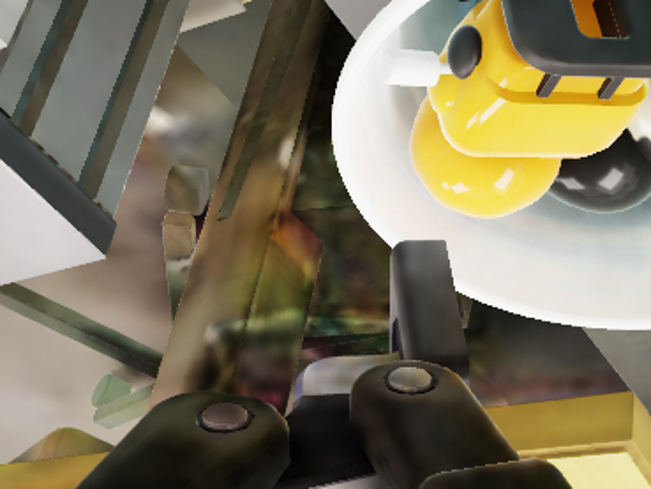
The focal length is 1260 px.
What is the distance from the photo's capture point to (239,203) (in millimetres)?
977

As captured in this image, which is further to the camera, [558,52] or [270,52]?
[270,52]

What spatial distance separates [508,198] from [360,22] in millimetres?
139

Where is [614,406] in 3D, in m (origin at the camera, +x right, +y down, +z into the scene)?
(0.113, 0.063, 0.485)

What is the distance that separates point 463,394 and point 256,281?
2.570 feet

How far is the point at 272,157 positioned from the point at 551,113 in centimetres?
79.0

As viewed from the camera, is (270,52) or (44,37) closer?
(44,37)

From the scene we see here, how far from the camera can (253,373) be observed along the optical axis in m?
0.869

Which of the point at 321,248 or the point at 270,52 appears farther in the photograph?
the point at 270,52

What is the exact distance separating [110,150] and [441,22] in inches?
4.62

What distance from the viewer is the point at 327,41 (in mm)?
1058

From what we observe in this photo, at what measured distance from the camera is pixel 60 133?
1.057ft

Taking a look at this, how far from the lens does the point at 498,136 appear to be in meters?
0.208

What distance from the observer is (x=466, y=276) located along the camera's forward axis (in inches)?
9.65

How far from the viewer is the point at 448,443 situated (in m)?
0.114

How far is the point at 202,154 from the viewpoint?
1566 millimetres

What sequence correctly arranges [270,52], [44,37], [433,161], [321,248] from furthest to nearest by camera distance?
[270,52] → [321,248] → [44,37] → [433,161]

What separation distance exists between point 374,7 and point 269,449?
247 millimetres

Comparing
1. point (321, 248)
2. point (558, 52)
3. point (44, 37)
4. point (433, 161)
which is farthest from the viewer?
point (321, 248)

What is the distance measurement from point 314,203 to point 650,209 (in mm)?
698

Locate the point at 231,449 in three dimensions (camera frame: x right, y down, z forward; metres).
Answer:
(-0.009, 0.019, 0.114)

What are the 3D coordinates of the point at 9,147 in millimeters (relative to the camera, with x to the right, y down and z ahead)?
(-76, -23, 304)

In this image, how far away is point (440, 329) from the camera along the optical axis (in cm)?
14.0
